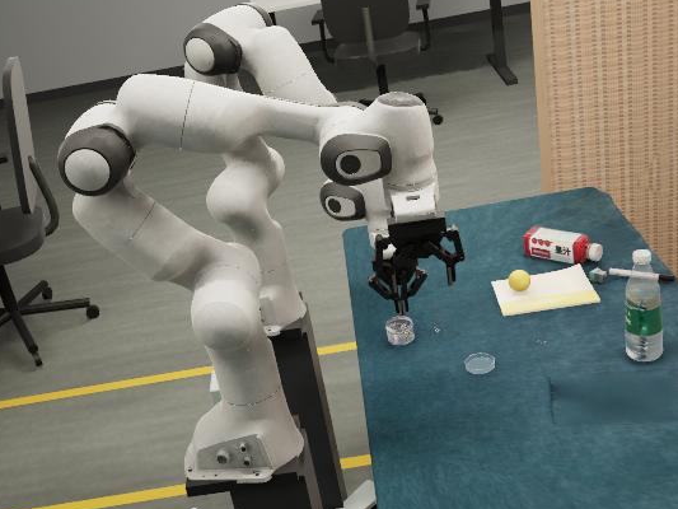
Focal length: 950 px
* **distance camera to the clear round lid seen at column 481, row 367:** 1.92 meters
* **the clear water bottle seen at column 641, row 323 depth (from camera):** 1.80 meters
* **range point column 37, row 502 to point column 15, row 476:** 0.19 meters
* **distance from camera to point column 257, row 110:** 1.51 meters
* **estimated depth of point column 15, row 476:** 3.10 meters
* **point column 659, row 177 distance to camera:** 2.65 meters
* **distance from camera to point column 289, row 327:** 2.14 meters
